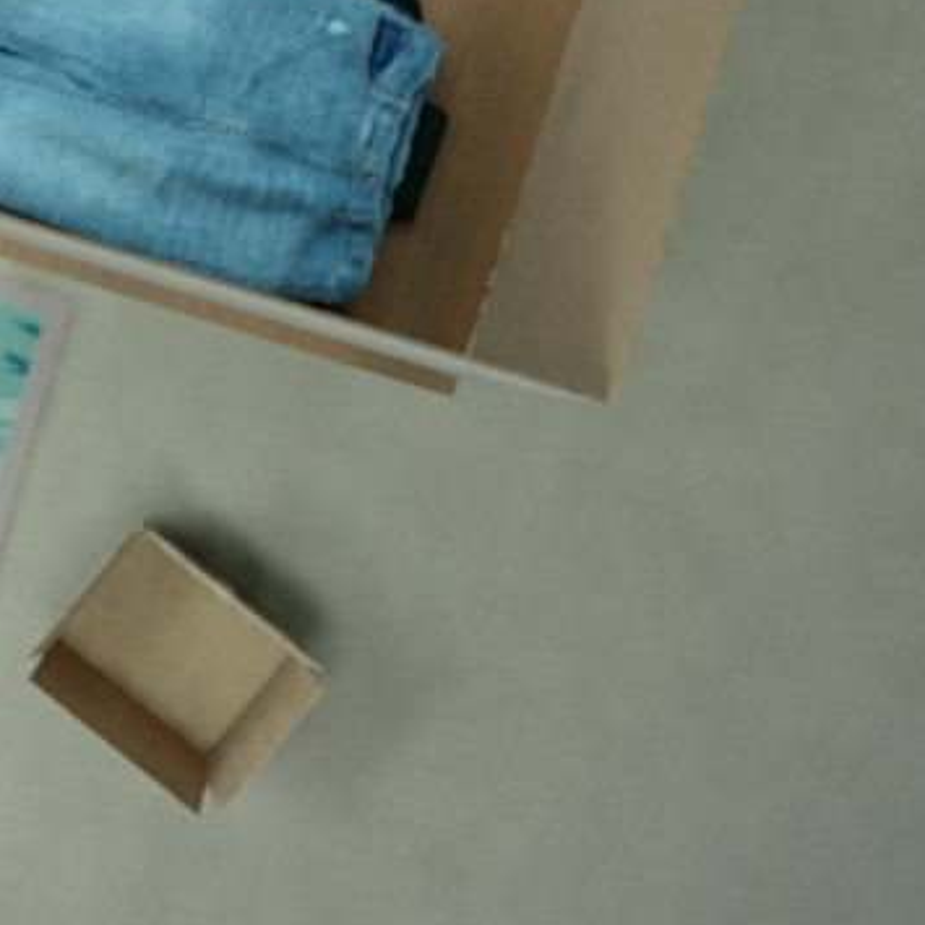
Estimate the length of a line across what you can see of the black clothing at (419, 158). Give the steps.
Real size ≈ 16.3 cm
Opposite edges: (399, 220), (437, 104)
Size in the image = sqrt((437 - 399)^2 + (220 - 104)^2) = 122 px
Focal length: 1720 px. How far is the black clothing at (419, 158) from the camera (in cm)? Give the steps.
Depth = focal length * real size / size in the image = 1720 * 16.3 / 122 = 229.8 cm
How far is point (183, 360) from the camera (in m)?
3.068
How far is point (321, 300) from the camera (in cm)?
228.8
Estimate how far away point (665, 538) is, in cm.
309.9
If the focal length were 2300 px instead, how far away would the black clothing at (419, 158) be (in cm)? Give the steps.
Depth = focal length * real size / size in the image = 2300 * 16.3 / 122 = 307.3 cm
